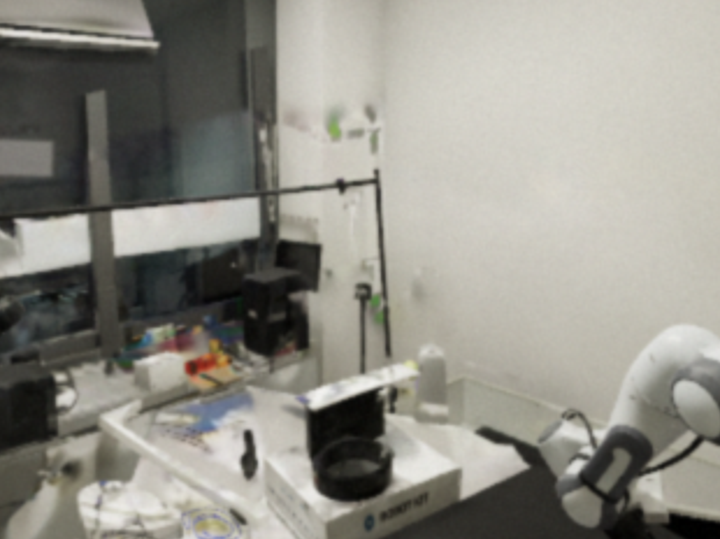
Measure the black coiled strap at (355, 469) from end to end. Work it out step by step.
Actual size ≈ 20.1 cm
Edge pixels: (311, 469), (392, 469)
Size in pixels = 392 - 311 = 81 px
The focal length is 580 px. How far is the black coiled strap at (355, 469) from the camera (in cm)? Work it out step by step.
Depth = focal length * actual size / size in pixels = 580 * 20.1 / 81 = 143.9 cm
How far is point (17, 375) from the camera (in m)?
1.797
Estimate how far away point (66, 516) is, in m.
1.957
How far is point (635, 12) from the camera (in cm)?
210.3
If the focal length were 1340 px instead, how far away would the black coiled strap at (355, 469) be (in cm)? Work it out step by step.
Depth = focal length * actual size / size in pixels = 1340 * 20.1 / 81 = 332.5 cm
